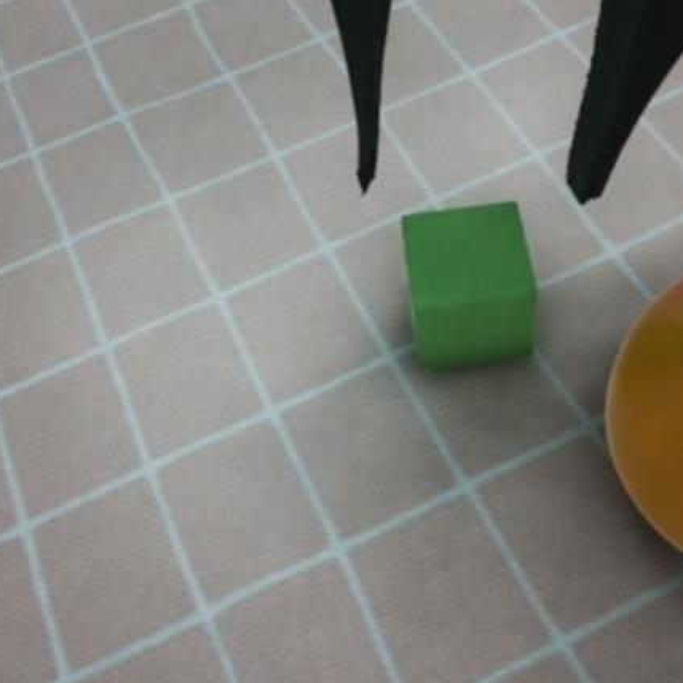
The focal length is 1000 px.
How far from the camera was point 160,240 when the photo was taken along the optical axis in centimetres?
33.6

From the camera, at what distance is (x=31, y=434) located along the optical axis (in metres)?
0.301

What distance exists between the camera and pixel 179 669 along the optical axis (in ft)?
0.852

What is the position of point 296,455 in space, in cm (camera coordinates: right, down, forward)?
(-1.3, 3.2, 28.9)

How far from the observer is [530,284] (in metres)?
0.271

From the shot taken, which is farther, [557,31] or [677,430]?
[557,31]

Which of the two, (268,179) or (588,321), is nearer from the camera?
(588,321)

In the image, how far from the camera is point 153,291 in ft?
1.066

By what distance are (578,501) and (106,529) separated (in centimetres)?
13.0

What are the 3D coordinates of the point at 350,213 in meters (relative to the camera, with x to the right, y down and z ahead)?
(0.003, -0.043, 0.333)

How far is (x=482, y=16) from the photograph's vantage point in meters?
0.376

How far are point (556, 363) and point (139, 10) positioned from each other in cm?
22.9

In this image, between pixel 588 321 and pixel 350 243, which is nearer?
pixel 588 321

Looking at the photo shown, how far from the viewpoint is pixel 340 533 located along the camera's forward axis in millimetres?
275

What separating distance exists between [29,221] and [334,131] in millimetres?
112

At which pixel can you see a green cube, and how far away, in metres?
[476,256], 0.278 metres

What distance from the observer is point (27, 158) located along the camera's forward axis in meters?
0.363

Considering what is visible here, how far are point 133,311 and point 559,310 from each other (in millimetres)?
134
